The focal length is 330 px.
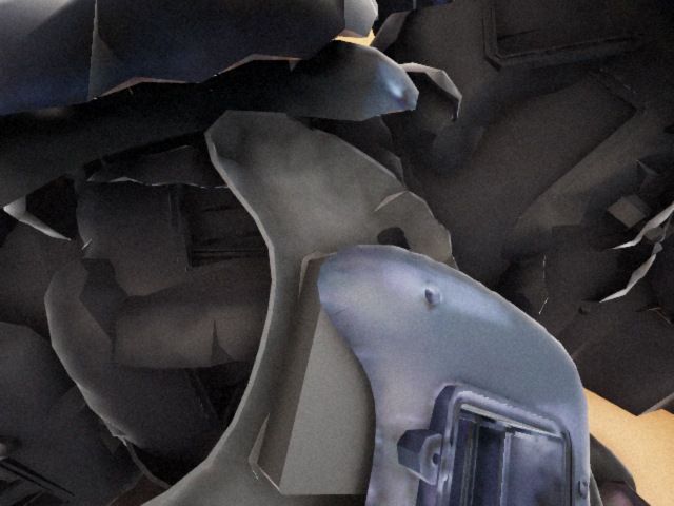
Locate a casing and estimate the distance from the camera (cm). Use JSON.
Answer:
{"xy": [497, 426], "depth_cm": 8.9}

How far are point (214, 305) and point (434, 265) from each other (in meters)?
0.062

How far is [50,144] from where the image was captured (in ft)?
0.238

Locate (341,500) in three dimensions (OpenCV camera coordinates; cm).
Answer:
(0.1, 6.9, 9.4)

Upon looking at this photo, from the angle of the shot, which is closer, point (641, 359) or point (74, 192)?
point (74, 192)

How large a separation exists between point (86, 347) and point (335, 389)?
7.3cm

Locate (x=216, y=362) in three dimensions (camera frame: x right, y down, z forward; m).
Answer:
(-0.034, 0.031, 0.095)

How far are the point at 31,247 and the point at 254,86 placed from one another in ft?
0.300

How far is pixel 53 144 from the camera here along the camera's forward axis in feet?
0.239

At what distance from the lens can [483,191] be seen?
0.462 feet

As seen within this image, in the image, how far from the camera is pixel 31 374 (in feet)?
0.332

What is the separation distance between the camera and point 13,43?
0.045 m

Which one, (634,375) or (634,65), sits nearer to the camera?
(634,65)

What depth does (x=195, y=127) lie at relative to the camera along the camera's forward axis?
8.7cm

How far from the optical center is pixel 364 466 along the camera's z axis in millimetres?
80

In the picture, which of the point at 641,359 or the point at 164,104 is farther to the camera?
the point at 641,359

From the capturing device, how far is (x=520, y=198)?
13.8 centimetres

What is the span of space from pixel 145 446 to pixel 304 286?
3.10 inches
